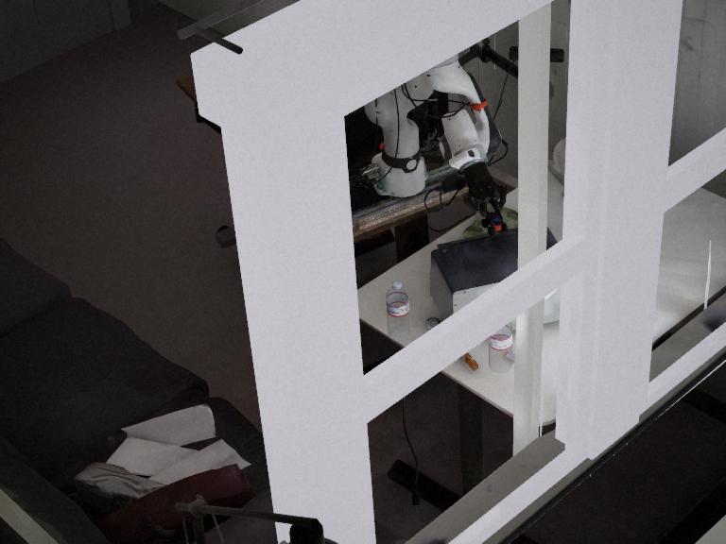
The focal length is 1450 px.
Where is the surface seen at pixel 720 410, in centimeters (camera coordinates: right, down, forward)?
(120.1, 46.5, 488.4)

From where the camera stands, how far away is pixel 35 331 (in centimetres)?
480.5

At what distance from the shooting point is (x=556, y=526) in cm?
455.9

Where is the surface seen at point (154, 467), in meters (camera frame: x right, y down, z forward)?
(-0.609, 0.573, 4.253)

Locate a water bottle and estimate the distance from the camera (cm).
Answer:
(394,322), 411.3 cm

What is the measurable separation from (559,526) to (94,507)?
149.5 centimetres

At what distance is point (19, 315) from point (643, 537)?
2.168m

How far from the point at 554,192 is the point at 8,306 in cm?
186.6

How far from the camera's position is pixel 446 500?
15.225 feet

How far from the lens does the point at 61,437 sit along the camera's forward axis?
14.461 ft

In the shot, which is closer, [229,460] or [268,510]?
[268,510]

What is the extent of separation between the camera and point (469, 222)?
4597 millimetres

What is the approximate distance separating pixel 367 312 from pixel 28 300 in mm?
1322

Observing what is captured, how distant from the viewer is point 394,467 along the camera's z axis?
15.652 feet

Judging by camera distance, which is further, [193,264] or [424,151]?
[193,264]

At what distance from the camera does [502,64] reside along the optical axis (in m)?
4.747

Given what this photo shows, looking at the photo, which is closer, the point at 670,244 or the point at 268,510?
the point at 268,510

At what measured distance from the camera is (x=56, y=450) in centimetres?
436.5
